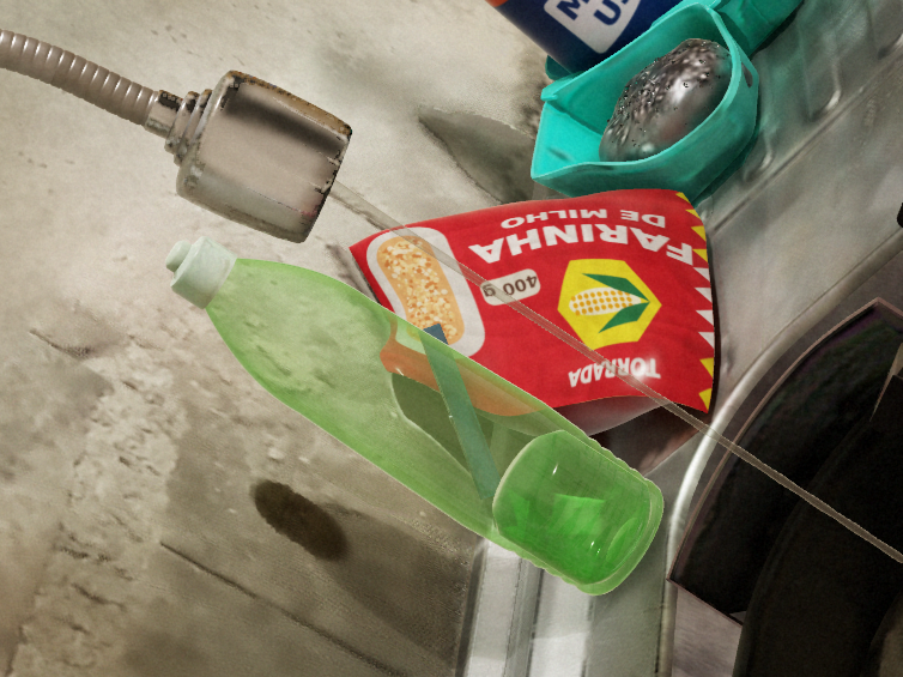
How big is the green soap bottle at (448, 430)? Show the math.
Physical span ≈ 24.6 cm
Edges: (165, 260), (646, 550)
Span in pixels = √((646 − 165)² + (550 − 260)²) = 562 px
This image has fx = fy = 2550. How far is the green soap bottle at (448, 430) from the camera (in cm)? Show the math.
Distance from the camera = focal length × physical span / span in pixels = 2550 × 24.6 / 562 = 111.6 cm
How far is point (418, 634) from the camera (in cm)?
116.1
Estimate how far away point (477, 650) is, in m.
1.156
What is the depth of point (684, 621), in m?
1.087
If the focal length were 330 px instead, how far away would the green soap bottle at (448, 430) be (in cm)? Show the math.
Distance from the camera = focal length × physical span / span in pixels = 330 × 24.6 / 562 = 14.4 cm
